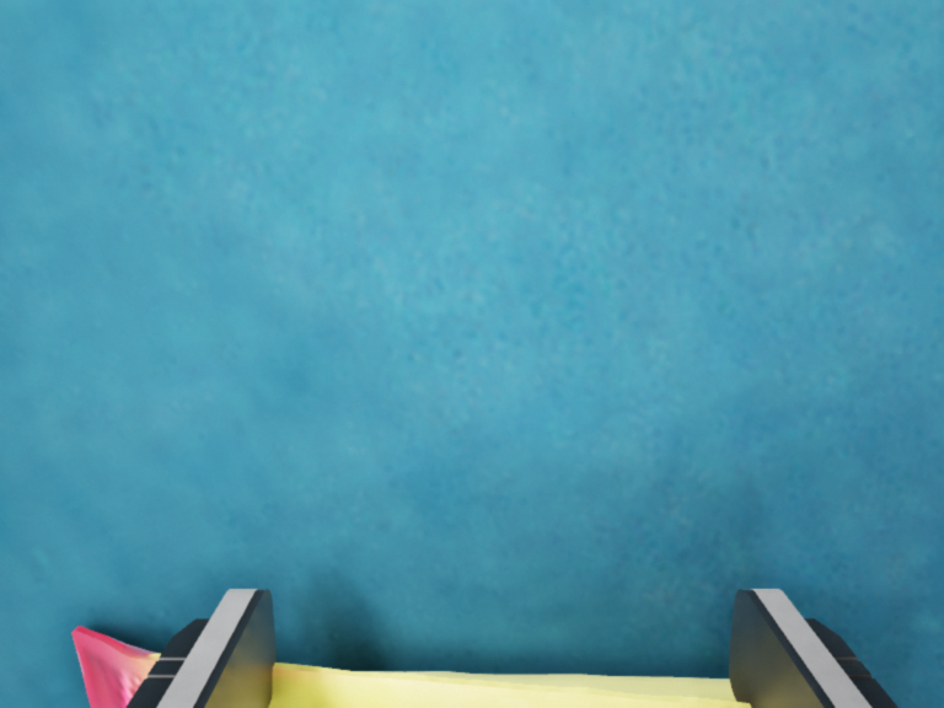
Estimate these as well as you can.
Prompt: Would the gripper still be short of the spot at pixel (x=644, y=368) after advancing 1 in in the direction it points?
a) No
b) Yes
Response: a

Prompt: What's the distance between the gripper's fingertips and the spot at pixel (x=623, y=336)?
a) 4.6 in
b) 2.3 in
c) 1.2 in
d) 9.2 in
Response: b

Prompt: Relative move from jaws to the spot at pixel (x=440, y=385)?
a) left by 0.5 in, then up by 1.6 in, then forward by 0.6 in
b) left by 0.5 in, then down by 1.6 in, then forward by 0.6 in
Response: a

Prompt: Must the jaws be moved left so they line up with the spot at pixel (x=644, y=368)?
a) Yes
b) No
Response: b

Prompt: Tell me the up/down offset of the spot at pixel (x=644, y=368) relative to the end effector's line of sight in the wrist image.
a) up by 1.8 in
b) down by 1.8 in
Response: a

